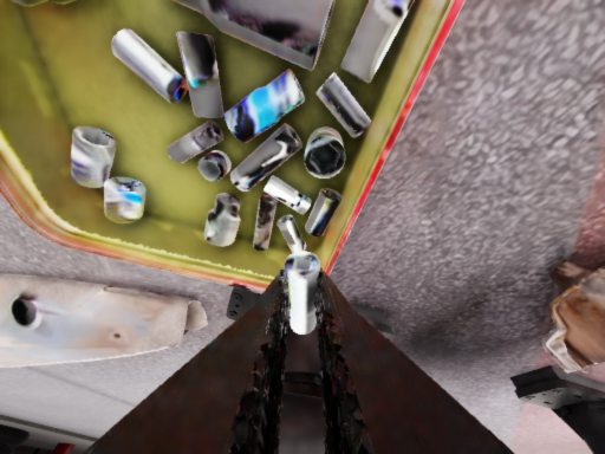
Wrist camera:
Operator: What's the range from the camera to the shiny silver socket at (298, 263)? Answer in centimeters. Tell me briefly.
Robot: Around 9.6 cm.
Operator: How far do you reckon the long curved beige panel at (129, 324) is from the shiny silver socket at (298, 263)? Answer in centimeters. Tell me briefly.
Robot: Just about 30.8 cm.
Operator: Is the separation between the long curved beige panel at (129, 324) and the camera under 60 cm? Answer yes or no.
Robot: yes
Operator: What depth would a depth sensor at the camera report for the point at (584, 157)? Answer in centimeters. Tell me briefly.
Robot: Somewhere near 14.0 cm.
